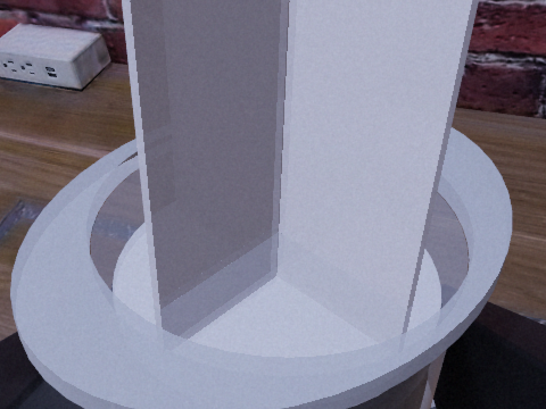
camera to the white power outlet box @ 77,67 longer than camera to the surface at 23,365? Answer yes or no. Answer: yes
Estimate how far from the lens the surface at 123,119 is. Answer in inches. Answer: about 31.5 in
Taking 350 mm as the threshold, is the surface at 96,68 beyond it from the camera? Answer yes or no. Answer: yes
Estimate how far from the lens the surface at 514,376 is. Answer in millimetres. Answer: about 82 mm
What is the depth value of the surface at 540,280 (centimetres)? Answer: about 56.1 cm
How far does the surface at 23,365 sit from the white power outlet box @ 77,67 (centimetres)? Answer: about 81.3 cm
